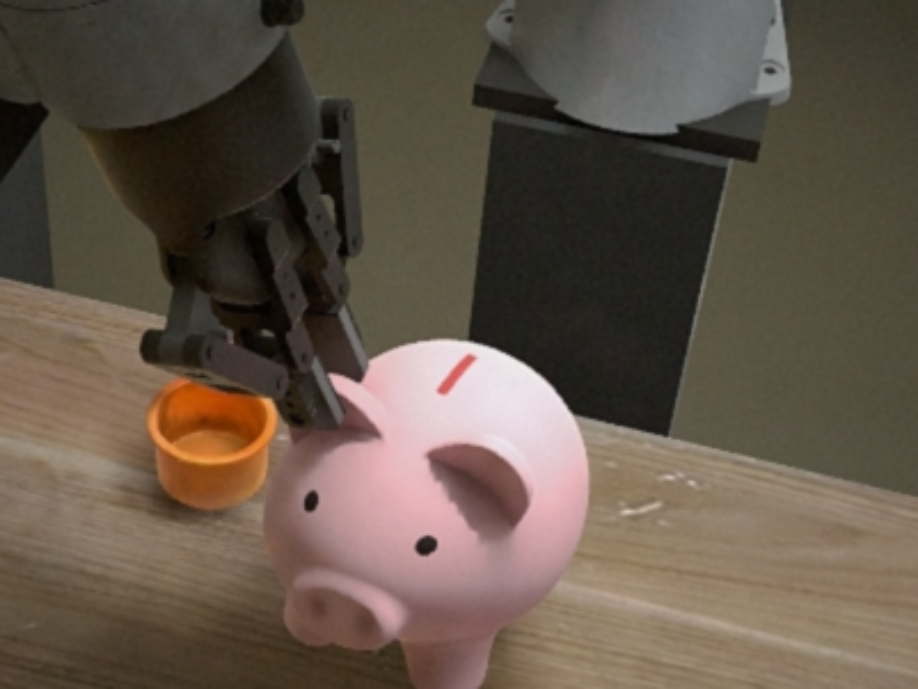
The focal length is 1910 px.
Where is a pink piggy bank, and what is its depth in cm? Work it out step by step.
Pixel: (465, 545)
Edges: (362, 649), (492, 348)
Size in the image = √((492 - 362)² + (649 - 348)²) = 328 px
Real size ≈ 13.3 cm
Distance = focal length · real size / size in the image = 1910 · 13.3 / 328 = 77.4 cm
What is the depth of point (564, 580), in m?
0.870
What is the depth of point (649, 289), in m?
1.181
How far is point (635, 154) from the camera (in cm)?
111.7
